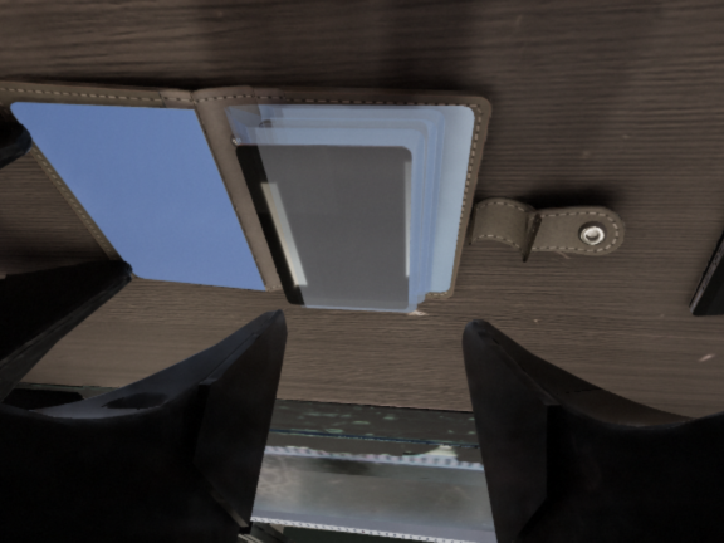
1. So how much further back is point [458, 517] than point [518, 500], then?
Options: 0.163 meters | 0.507 meters | 0.893 meters | 0.288 meters
0.507 meters
2. Please estimate how far point [487, 55] lies from point [518, 500].
Options: 0.114 meters | 0.066 meters
0.114 meters
3. Can you tell how far point [326, 470] is from the camera?
Options: 0.775 meters | 0.479 meters | 0.296 meters | 1.253 meters
0.479 meters
4. between point [166, 503] and point [487, 55] which is further from camera
Options: point [487, 55] | point [166, 503]
point [487, 55]
5. In this photo, does point [630, 383] lie less than 0.45 meters from the point the shot was taken from?
Options: Yes | No
Yes
